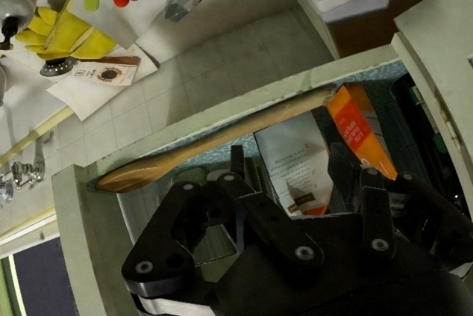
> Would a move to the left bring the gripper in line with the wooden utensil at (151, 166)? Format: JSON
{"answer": true}
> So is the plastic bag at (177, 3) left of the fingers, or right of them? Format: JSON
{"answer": "left"}
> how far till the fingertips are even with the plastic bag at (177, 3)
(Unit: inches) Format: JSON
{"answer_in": 10.0}
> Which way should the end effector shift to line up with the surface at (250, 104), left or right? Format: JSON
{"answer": "left"}
